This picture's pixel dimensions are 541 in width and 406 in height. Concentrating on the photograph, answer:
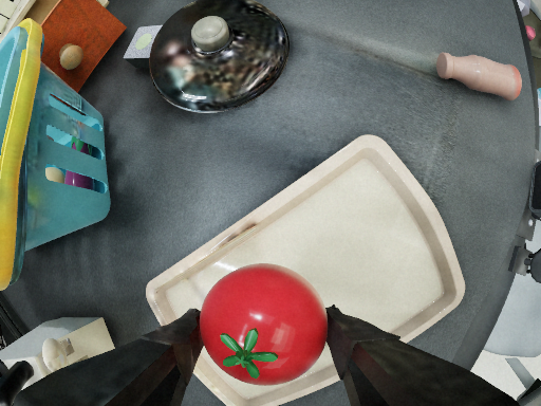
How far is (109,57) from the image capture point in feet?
0.680

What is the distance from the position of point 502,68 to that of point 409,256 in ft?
0.560

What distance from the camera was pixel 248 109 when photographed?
0.583 ft

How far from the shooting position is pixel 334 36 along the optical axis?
0.167m

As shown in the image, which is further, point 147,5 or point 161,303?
point 147,5

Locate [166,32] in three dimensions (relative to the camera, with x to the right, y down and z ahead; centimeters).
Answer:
(-8.5, -13.9, 15.9)

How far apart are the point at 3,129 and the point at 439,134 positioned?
27.5cm

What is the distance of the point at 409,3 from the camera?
155 millimetres

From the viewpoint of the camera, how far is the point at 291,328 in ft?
0.239

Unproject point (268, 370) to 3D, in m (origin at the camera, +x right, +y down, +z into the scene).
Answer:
(-0.001, 0.055, 0.070)

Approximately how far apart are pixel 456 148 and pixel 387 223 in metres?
0.084

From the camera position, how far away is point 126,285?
19.5 centimetres

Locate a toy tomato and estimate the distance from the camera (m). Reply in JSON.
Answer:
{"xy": [265, 331], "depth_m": 0.071}

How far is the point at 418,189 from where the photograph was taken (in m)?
0.145

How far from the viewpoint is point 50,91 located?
0.384 feet

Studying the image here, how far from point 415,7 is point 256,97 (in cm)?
17.9

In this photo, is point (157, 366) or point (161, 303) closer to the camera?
point (157, 366)

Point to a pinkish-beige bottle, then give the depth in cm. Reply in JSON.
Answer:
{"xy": [510, 85], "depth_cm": 11.6}

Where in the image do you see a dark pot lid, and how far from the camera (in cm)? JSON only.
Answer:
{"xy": [199, 63], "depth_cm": 15.8}

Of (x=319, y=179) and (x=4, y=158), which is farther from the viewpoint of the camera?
(x=319, y=179)
